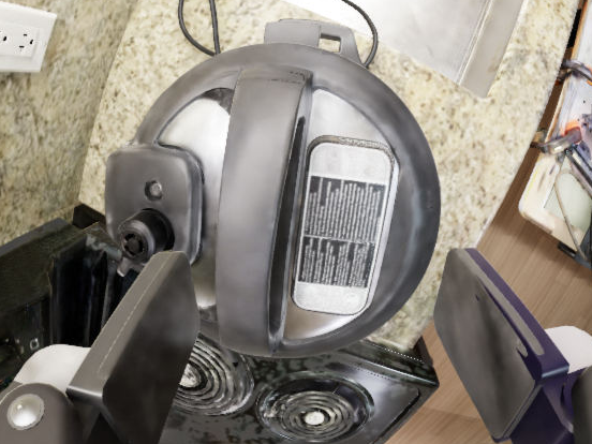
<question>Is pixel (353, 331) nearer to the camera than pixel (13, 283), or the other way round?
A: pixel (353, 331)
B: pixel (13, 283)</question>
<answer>A</answer>
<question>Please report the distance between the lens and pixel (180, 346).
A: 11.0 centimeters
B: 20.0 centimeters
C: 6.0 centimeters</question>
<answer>C</answer>
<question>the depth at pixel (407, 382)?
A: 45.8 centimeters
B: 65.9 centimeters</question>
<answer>A</answer>
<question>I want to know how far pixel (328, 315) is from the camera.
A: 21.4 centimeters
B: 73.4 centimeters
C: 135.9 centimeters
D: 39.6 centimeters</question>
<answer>A</answer>
